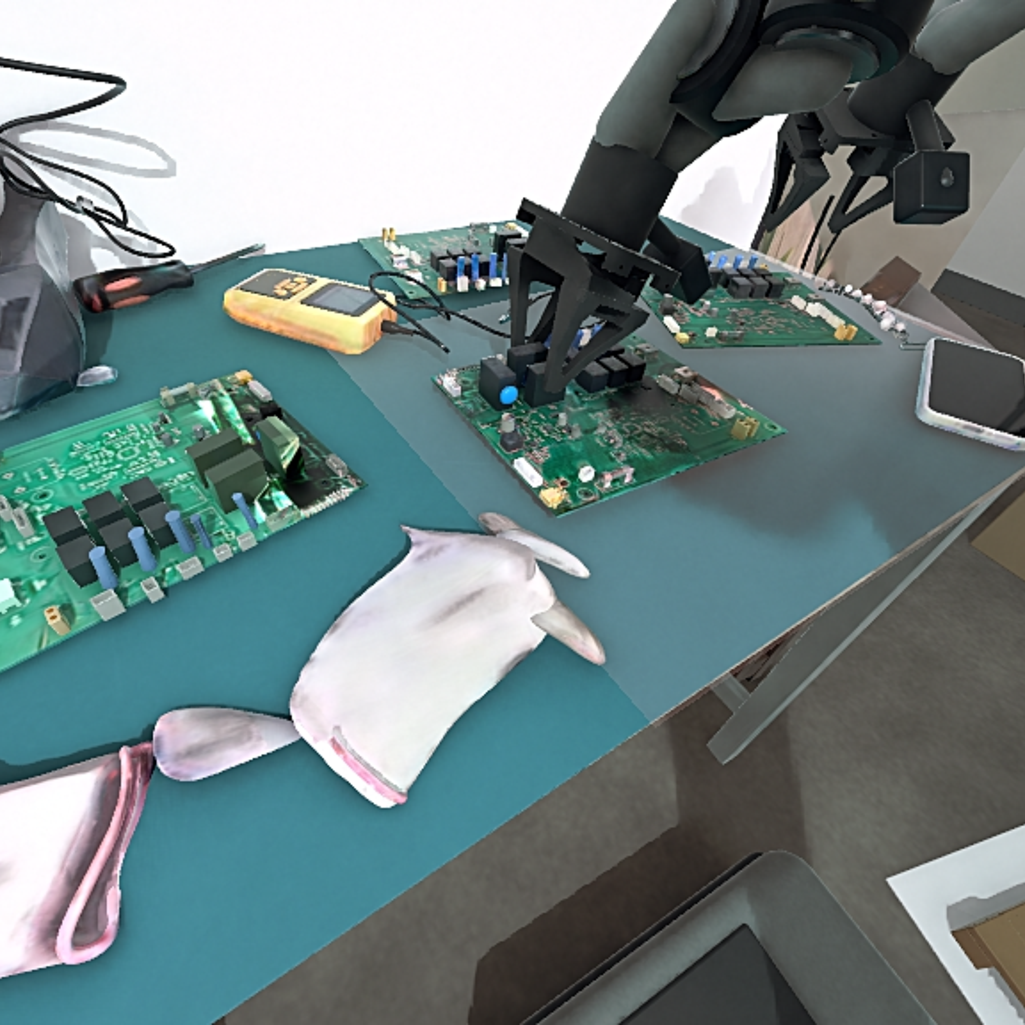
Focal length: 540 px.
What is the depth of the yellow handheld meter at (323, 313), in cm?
46.4
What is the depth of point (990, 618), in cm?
122.4
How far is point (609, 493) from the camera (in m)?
0.326
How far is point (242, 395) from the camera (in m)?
0.394
